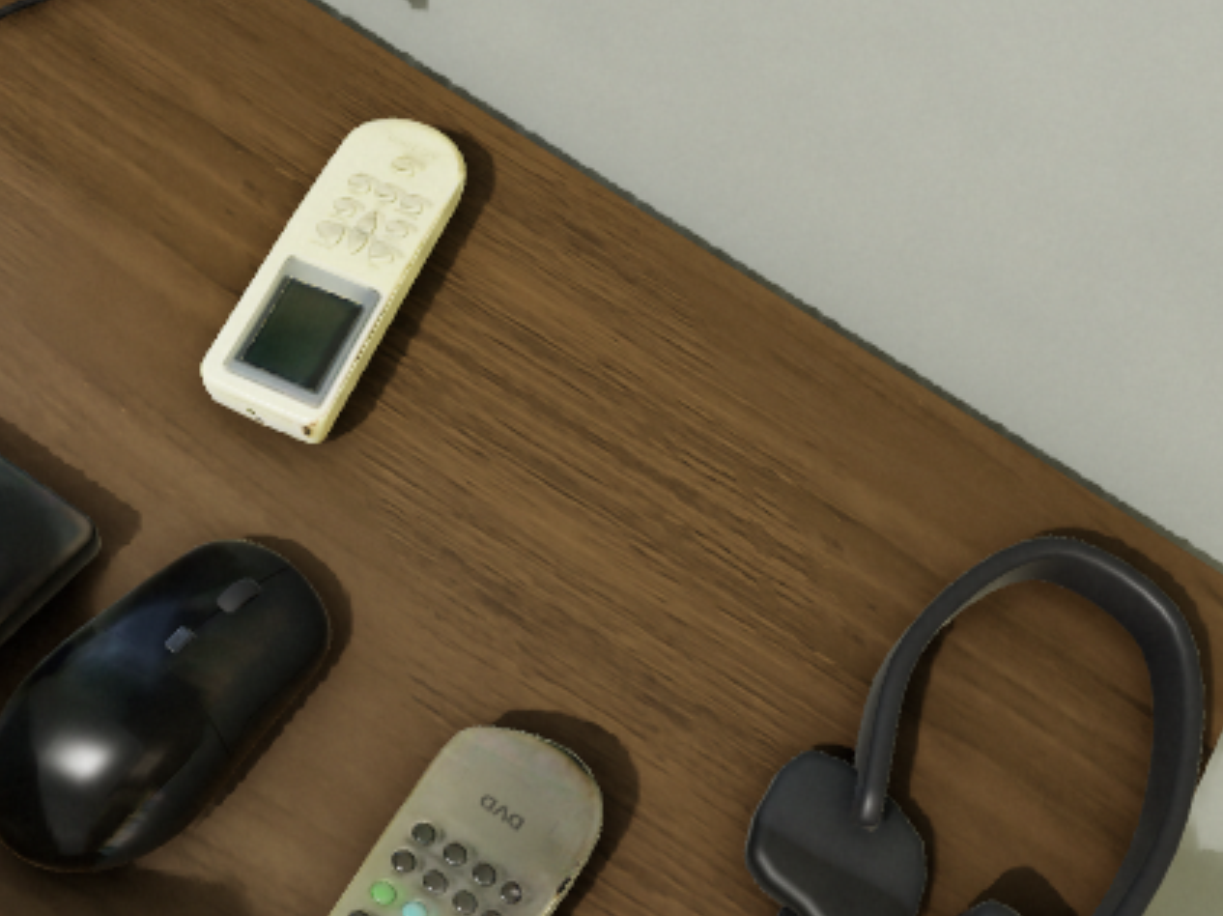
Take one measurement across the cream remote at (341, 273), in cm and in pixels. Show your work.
True span: about 4.7 cm
Opposite edges: (278, 237), (399, 307)
Span in the image = sqrt((399 - 278)^2 + (307 - 237)^2) = 140 px
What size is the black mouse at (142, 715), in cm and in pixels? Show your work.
True span: about 11.2 cm
Opposite edges: (10, 849), (293, 565)
Span in the image = sqrt((293 - 10)^2 + (849 - 565)^2) = 401 px
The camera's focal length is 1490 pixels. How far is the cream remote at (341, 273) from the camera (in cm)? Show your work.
Depth = focal length * true span / span in the image = 1490 * 4.7 / 140 = 50.0 cm
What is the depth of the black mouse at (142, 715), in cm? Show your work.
Depth = focal length * true span / span in the image = 1490 * 11.2 / 401 = 41.6 cm
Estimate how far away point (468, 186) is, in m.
0.557
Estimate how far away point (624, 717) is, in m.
0.480
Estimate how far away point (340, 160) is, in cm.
52.6
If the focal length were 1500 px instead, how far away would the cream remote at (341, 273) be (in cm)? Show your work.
Depth = focal length * true span / span in the image = 1500 * 4.7 / 140 = 50.4 cm
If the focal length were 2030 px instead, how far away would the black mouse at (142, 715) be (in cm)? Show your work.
Depth = focal length * true span / span in the image = 2030 * 11.2 / 401 = 56.7 cm
